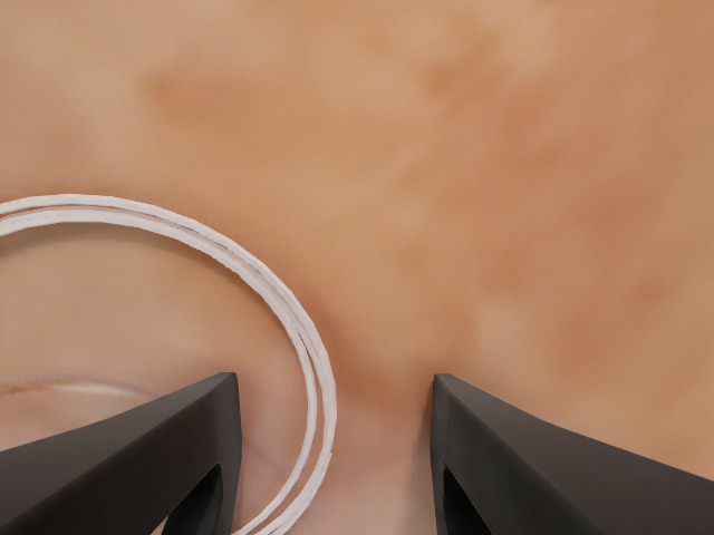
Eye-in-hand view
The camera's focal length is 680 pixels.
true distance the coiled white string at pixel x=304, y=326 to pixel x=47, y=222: 3.7 cm.
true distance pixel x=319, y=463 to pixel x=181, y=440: 3.7 cm.
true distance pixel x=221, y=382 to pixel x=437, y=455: 3.2 cm.
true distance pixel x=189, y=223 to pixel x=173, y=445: 3.1 cm.
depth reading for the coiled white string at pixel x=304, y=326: 9.6 cm.
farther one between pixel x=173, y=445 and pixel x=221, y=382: Pixel x=221, y=382.
